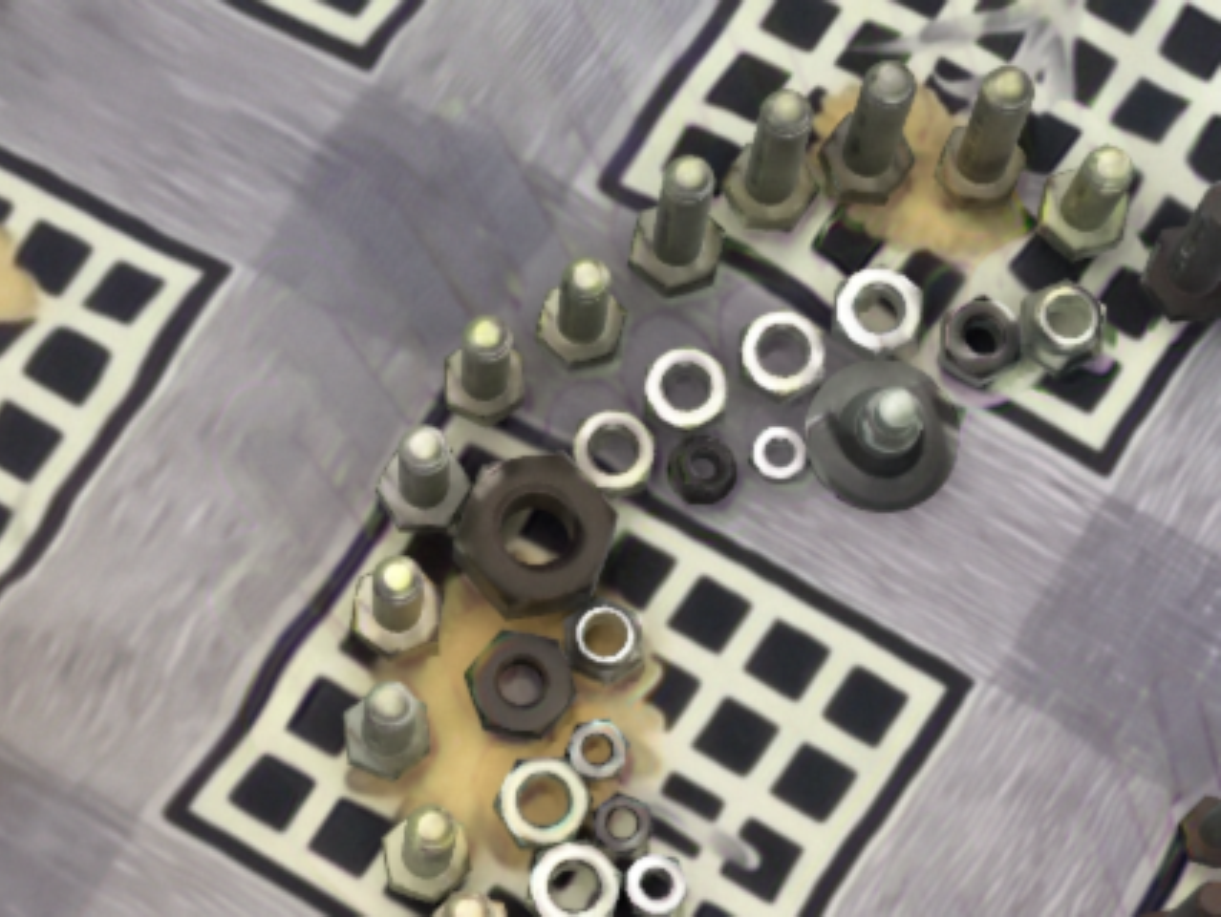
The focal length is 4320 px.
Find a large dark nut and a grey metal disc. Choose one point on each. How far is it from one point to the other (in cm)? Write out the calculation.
Large dark nut: at (571, 497), depth ≈ 93.4 cm
Grey metal disc: at (892, 465), depth ≈ 95.0 cm
Gap across the image ≈ 7.1 cm
Depth gap = 95.0 − 93.4 = 1.6 cm
Distance = √(gap across the image² + depth gap²) = √(7.1² + 1.6²) = 7.3 cm
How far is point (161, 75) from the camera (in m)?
0.980
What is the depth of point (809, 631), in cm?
95.1
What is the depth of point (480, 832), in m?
0.939
